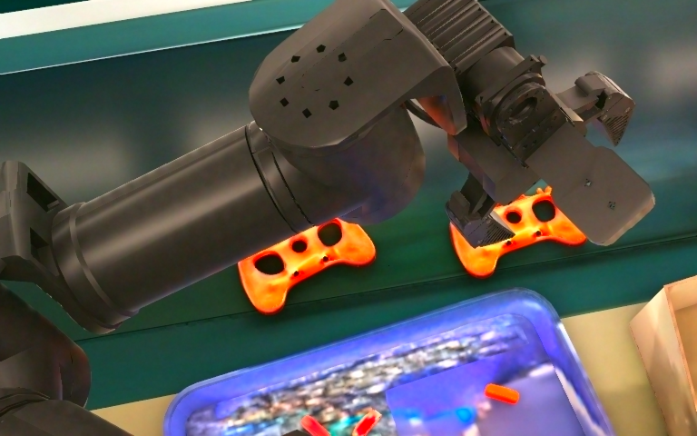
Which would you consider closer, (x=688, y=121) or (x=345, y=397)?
(x=345, y=397)

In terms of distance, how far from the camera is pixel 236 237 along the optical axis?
490mm

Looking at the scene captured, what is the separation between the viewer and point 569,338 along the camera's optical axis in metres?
0.84

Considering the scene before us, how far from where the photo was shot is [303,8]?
1.09 m

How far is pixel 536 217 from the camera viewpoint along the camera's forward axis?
0.94m

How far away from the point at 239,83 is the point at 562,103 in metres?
0.55

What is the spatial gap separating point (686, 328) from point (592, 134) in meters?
0.25

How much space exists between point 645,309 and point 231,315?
1.405 ft

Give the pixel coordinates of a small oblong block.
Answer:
(363,426)

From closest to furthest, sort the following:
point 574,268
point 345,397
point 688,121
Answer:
point 345,397, point 574,268, point 688,121

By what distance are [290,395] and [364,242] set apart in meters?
0.18

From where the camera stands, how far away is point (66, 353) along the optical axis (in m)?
0.52

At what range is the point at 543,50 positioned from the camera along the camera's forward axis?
105.9cm

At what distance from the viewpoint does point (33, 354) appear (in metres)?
0.48

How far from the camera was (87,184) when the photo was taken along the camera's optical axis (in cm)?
95.9

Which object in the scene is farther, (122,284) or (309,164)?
(122,284)

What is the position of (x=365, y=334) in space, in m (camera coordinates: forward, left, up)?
(0.838, -0.017, -0.117)

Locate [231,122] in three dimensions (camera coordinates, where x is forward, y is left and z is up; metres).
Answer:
(1.003, 0.140, 0.115)
